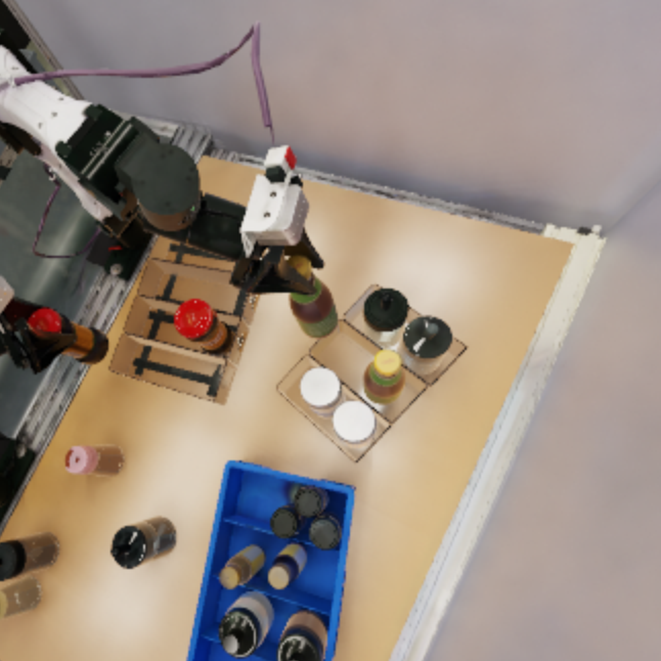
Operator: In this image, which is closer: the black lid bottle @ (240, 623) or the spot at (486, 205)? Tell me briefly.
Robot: The closer one is the black lid bottle @ (240, 623).
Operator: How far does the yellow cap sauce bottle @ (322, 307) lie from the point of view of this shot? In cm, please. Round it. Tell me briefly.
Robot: It's roughly 56 centimetres from the lens.
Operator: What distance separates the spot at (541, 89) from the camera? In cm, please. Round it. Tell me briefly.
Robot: About 64 centimetres from the camera.
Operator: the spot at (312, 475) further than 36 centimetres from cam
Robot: Yes
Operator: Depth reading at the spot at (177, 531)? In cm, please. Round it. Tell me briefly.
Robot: Depth: 66 centimetres.
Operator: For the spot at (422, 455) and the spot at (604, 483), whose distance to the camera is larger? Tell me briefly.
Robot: The farther one is the spot at (422, 455).
